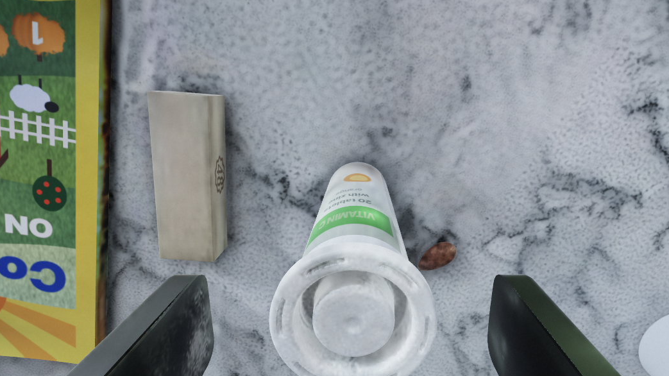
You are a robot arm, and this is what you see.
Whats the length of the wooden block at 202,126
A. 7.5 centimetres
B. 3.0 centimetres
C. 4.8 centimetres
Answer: A
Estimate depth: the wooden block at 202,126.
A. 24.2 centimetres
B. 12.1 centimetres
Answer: B
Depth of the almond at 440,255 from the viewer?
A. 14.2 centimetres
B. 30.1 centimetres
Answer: A
